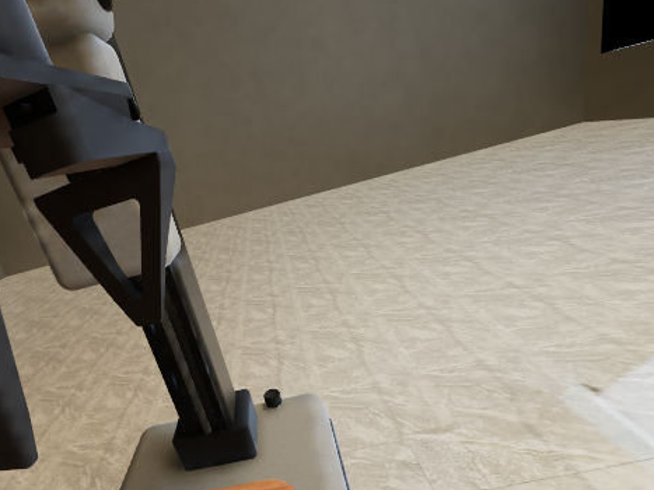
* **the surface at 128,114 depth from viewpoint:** 14.1 centimeters
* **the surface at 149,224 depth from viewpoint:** 15.5 centimeters
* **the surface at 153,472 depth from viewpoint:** 68.5 centimeters
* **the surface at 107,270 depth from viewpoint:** 16.0 centimeters
